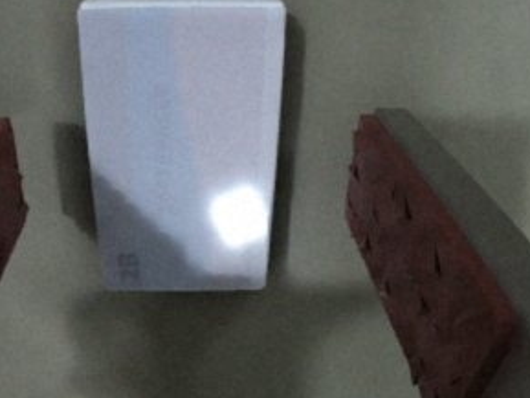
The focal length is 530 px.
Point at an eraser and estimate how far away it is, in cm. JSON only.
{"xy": [200, 90], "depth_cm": 7.4}
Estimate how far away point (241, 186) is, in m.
0.08
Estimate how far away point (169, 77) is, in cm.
7.3
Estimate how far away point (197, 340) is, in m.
0.11
